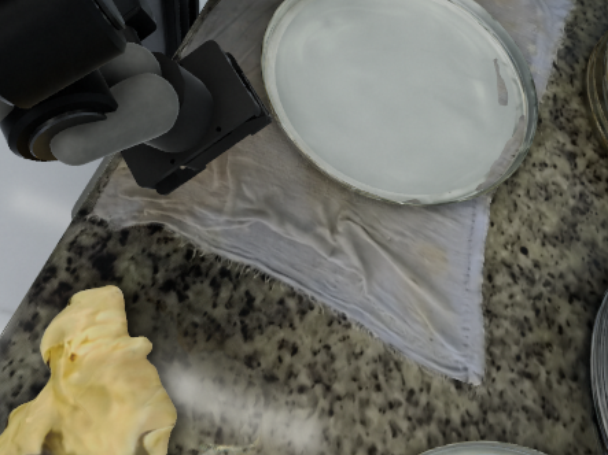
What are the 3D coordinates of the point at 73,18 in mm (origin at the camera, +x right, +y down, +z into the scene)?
(-91, -83, 200)

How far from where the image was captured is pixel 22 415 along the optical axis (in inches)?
16.95

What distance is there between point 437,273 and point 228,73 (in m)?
0.32

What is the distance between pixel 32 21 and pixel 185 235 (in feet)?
1.12

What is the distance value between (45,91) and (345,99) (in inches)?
17.20

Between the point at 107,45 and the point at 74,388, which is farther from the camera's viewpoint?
the point at 74,388

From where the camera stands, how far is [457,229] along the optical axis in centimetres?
58.3

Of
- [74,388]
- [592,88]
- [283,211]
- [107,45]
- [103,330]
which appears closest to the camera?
[107,45]

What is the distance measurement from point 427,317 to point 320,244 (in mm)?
131

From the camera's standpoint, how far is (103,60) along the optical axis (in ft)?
0.74

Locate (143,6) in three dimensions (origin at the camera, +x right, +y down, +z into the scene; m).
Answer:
(-0.117, -0.162, 0.367)

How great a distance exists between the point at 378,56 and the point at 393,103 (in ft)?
0.23

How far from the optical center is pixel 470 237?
581 mm

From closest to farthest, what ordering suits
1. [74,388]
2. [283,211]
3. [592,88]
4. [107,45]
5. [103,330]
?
[107,45], [74,388], [103,330], [283,211], [592,88]

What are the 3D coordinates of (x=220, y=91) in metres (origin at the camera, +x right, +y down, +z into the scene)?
(-0.059, -0.097, 0.358)

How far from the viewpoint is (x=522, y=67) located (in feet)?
2.20

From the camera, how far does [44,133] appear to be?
25.3 cm

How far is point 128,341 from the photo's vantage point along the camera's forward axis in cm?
47.2

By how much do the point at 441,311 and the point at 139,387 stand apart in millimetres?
299

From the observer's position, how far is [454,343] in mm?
536

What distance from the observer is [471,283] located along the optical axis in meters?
0.56

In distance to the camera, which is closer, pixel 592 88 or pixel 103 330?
pixel 103 330
